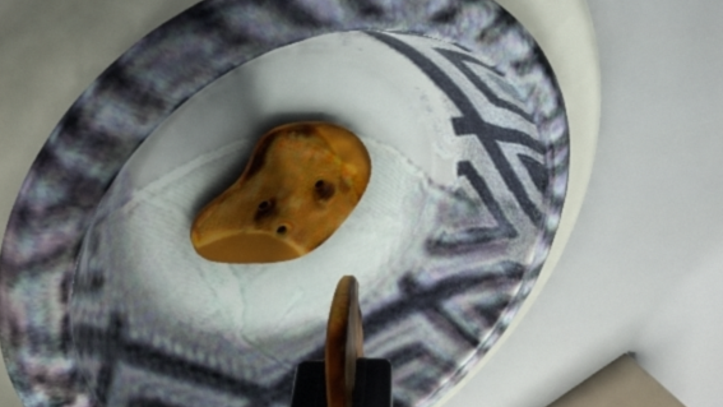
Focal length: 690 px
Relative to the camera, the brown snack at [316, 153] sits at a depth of 19 centimeters.
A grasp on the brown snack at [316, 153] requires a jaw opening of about 5 centimeters.
